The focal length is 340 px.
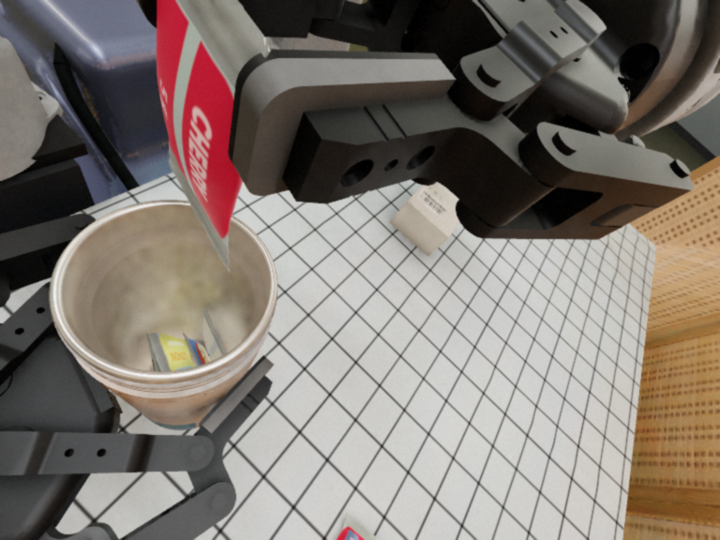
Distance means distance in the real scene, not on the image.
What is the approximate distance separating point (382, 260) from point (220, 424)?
351 mm

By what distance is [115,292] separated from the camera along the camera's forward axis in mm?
129

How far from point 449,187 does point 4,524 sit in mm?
163

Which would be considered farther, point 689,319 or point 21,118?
point 689,319

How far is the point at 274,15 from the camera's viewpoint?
0.08 metres

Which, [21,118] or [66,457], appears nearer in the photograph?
[66,457]

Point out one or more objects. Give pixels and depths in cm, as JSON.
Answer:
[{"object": "blue candy packet", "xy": [199, 358], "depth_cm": 19.2}]

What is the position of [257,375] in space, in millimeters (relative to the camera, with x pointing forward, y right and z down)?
(151, -46, 47)

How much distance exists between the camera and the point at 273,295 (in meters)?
0.12

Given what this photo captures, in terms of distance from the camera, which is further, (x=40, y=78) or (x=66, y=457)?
(x=40, y=78)

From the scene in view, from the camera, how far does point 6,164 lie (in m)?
0.32

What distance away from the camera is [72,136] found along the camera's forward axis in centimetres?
36.1

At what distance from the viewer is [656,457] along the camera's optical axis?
2.428ft

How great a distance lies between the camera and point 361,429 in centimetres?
35.2

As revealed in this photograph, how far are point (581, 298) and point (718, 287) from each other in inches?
24.88

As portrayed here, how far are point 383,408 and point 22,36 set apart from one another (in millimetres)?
681

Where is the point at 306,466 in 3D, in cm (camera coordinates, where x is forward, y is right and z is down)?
(31.7, -5.1, 18.5)

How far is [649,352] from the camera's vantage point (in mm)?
980
